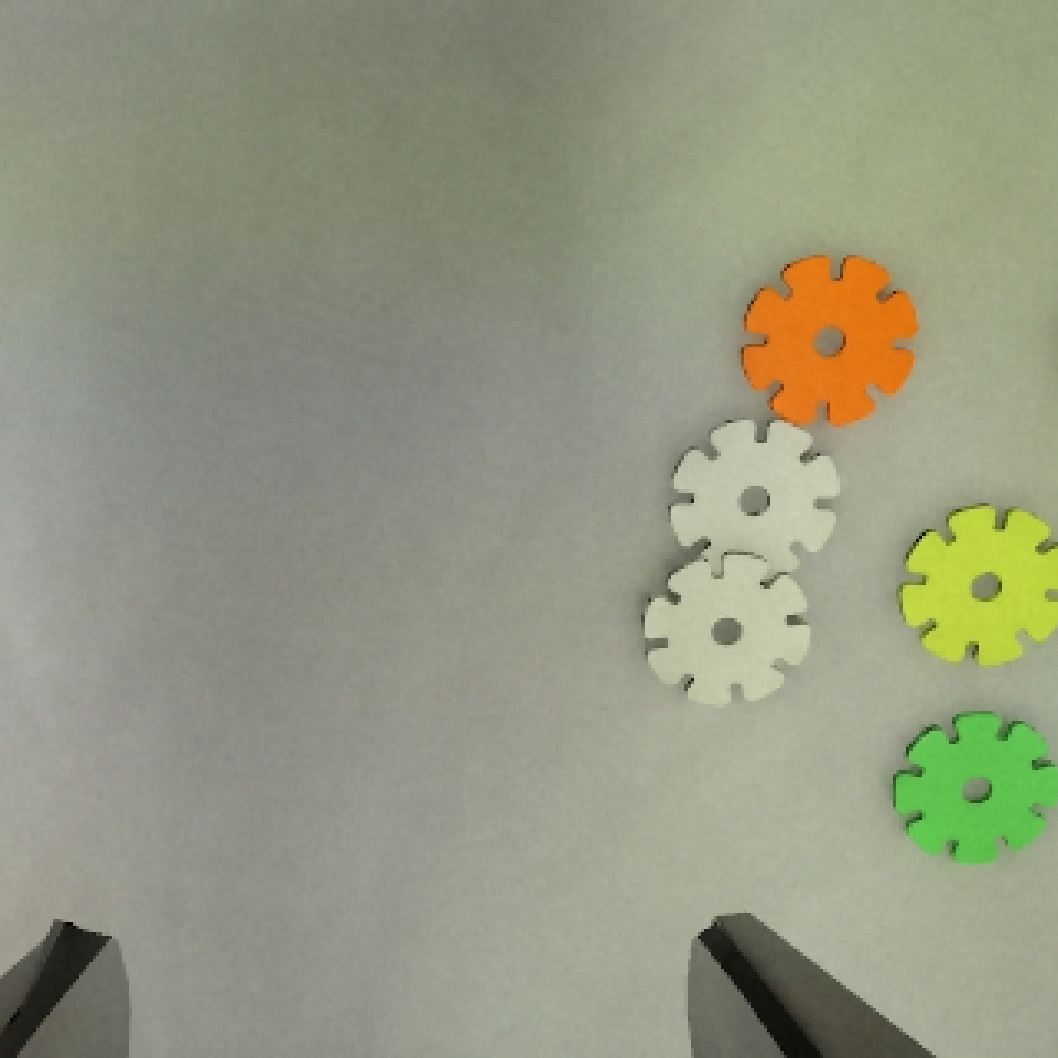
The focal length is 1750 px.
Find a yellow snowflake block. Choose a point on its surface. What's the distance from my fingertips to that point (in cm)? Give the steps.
Where the fingertips would meet: pixel (393, 910), depth ≈ 13.8 cm
Yellow snowflake block: pixel (950, 629), depth ≈ 33.6 cm
Forward = object depth − fingertip depth = 33.6 − 13.8 = 19.8 cm
Right of the fingertips ≈ 11.5 cm
Down from the fingertips ≈ -1.1 cm
Distance = √(forward² + right² + down²) = √(19.8² + 11.5² + (-1.1)²) = 22.9 cm
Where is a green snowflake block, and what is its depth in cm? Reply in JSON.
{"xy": [1000, 765], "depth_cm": 34.3}
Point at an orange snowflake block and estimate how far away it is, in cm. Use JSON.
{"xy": [805, 365], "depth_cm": 32.3}
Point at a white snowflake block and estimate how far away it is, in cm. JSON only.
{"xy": [722, 524], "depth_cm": 33.2}
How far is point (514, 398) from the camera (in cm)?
33.0
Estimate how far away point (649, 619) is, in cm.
33.7
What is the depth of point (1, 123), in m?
0.320
